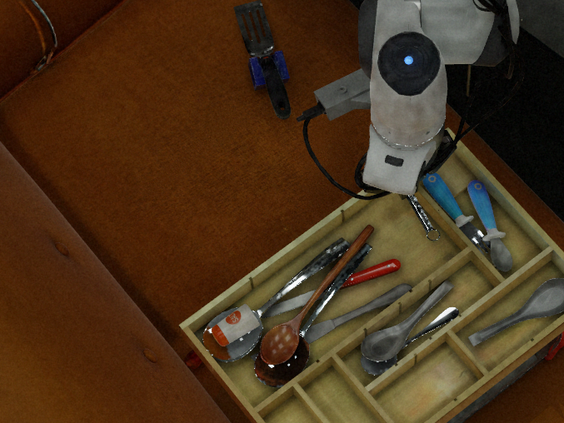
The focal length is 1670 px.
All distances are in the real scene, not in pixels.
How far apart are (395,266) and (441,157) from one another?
18.8cm

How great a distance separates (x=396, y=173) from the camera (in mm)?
1952

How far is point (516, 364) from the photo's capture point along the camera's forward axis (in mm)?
2100

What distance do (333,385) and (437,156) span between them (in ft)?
1.056

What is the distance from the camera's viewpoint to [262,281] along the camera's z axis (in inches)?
85.68

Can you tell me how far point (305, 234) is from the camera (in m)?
2.162

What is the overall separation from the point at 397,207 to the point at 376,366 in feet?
0.736

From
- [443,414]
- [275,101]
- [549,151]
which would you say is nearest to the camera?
[443,414]

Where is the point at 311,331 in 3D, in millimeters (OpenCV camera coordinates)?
(37, 154, 2141)

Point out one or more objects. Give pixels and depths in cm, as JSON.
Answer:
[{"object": "table knife", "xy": [400, 289], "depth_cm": 215.2}, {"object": "brown spoon", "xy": [272, 349], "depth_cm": 211.8}, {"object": "red handled utensil", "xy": [380, 271], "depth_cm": 216.3}]

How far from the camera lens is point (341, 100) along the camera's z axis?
2.015 metres

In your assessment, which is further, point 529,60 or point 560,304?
point 529,60

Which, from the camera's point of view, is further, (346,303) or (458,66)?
(458,66)

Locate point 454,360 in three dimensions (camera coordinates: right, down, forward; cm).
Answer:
(21.9, 18.9, 211.9)

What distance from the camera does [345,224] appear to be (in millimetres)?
2203

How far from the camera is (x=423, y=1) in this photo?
6.235 feet

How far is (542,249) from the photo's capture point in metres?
2.168

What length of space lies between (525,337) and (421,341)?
131 millimetres
